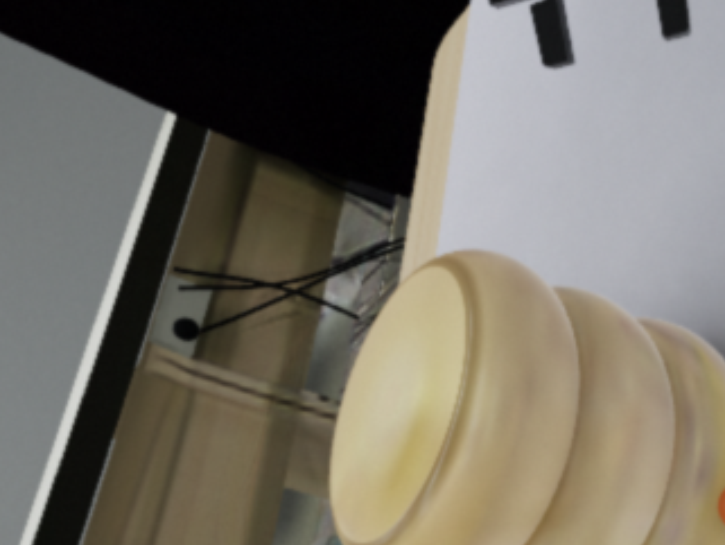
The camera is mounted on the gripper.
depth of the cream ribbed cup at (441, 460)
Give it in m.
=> 0.214
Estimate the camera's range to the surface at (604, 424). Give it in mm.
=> 224
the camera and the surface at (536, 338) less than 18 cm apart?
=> No.
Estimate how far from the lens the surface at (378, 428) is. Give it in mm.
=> 258
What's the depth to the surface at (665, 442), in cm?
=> 22.9
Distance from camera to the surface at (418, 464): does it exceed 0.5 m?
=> No.
